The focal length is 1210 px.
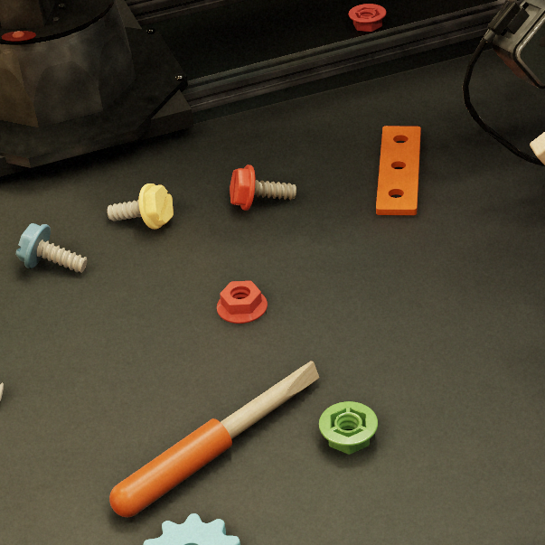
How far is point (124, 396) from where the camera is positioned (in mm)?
756

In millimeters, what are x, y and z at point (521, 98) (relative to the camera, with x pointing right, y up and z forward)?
(204, 142, 987)

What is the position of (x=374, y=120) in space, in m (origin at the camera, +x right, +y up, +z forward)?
(0.083, 0.123, 0.978)

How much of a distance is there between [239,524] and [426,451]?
117 millimetres

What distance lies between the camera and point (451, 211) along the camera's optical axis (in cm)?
87.6

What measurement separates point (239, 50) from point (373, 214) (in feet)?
0.92

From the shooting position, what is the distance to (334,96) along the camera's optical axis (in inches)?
39.84

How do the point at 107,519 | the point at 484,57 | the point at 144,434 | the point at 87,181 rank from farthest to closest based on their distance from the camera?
the point at 484,57 > the point at 87,181 > the point at 144,434 > the point at 107,519

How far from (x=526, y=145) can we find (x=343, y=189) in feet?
0.49

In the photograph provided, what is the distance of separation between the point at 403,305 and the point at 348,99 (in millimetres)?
265

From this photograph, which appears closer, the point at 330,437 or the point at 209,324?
the point at 330,437

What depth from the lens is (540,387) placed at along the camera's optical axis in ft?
2.41

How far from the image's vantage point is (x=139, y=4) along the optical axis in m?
1.13

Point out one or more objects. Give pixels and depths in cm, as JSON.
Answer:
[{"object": "orange handled screwdriver", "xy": [200, 440], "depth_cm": 69.5}, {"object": "blue gear", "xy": [210, 533], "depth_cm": 65.5}, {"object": "red screw", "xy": [243, 195], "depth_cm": 87.9}, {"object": "red nut", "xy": [235, 305], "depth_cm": 79.5}, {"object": "green ring nut", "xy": [342, 417], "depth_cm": 71.1}, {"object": "blue-headed screw", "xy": [38, 244], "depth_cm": 84.8}]

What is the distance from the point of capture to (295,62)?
1.02m

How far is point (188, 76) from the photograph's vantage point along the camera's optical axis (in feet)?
3.47

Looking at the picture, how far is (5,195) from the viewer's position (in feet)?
3.07

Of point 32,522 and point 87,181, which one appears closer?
point 32,522
